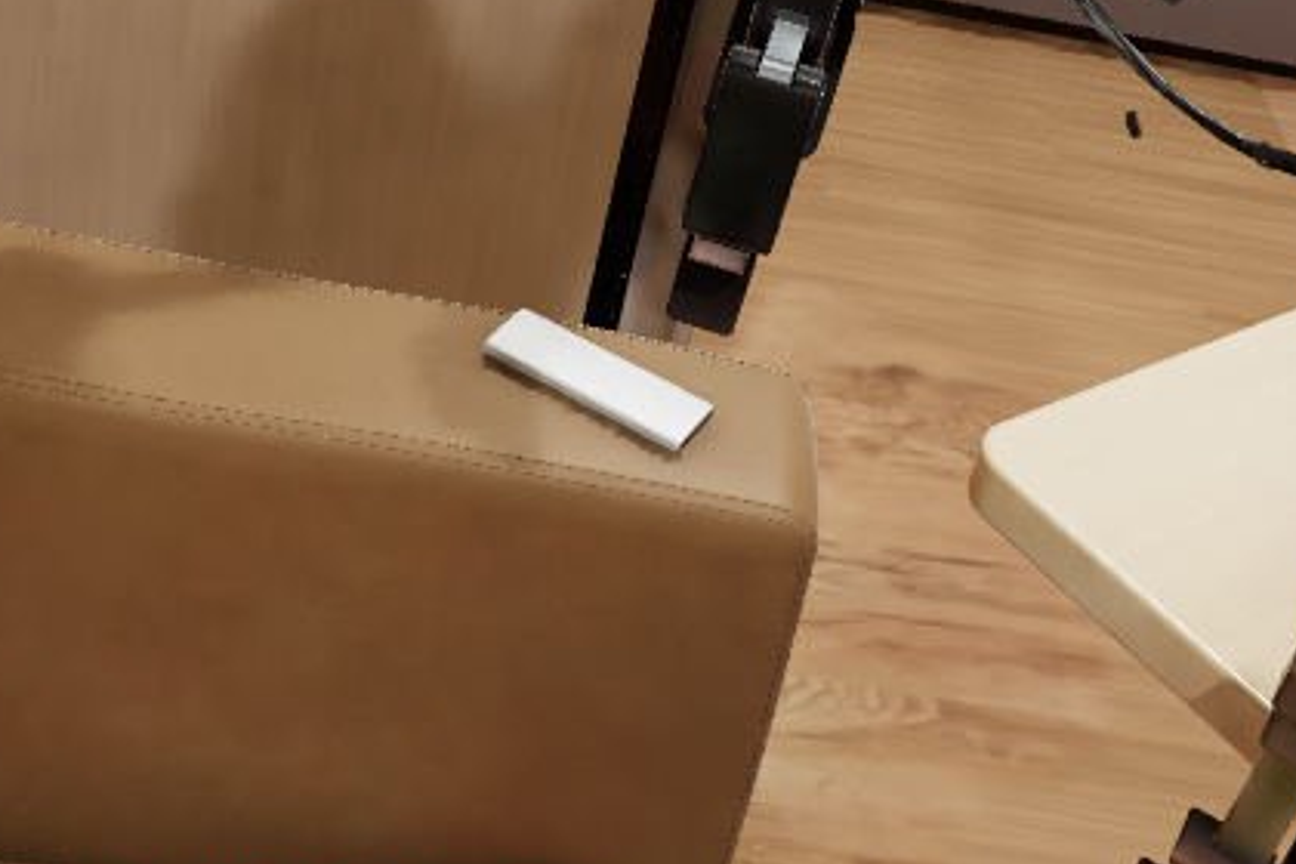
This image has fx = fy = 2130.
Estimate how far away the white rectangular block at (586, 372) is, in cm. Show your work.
Actual span: about 9.3 cm
Endpoints: (500, 327), (699, 431)
Span in the image = sqrt((699 - 500)^2 + (431 - 327)^2) = 225 px
Distance = focal length * actual span / span in the image = 2130 * 9.3 / 225 = 88.0 cm
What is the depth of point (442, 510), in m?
0.823
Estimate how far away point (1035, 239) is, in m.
2.366
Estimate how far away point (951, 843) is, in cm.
160.6
